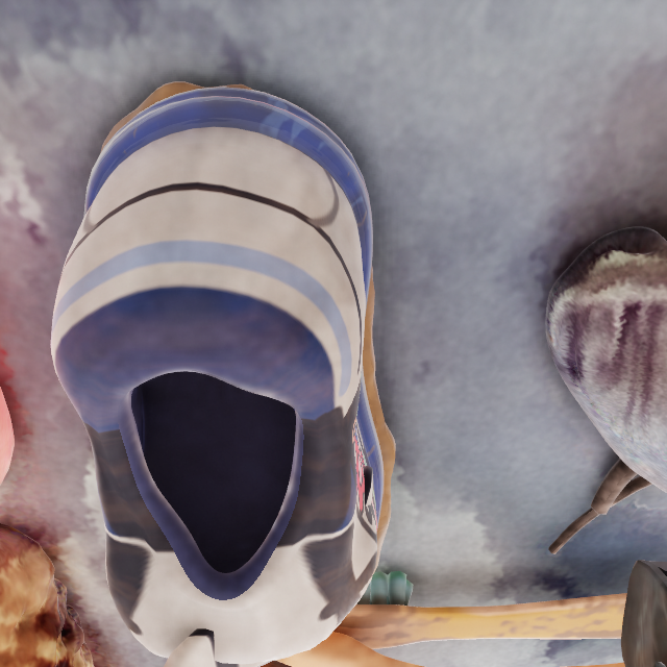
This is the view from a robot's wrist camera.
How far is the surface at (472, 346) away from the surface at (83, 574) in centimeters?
16.5 cm
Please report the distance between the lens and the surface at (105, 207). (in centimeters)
10.4 cm
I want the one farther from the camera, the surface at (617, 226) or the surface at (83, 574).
The surface at (83, 574)
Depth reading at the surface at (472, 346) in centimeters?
18.1 cm
